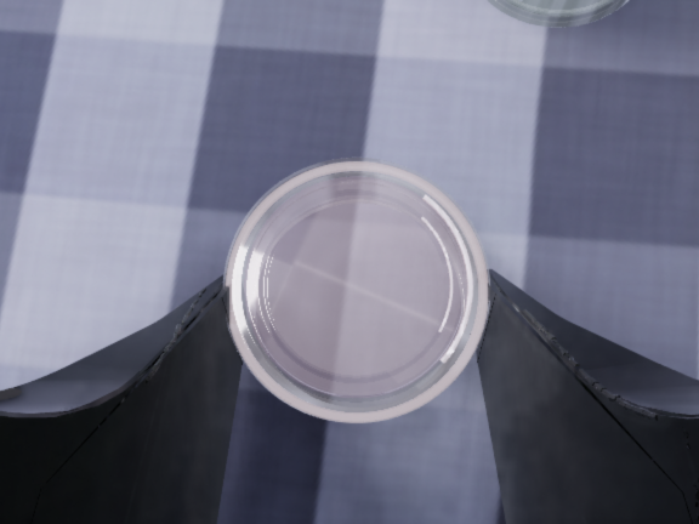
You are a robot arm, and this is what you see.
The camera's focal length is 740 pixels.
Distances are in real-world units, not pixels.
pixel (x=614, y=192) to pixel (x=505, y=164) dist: 1.0 inches.
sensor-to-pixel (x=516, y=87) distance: 6.8 inches.
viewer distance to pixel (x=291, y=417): 6.4 inches.
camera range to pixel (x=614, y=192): 6.6 inches.
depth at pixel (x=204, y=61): 7.0 inches.
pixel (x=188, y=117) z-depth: 6.9 inches.
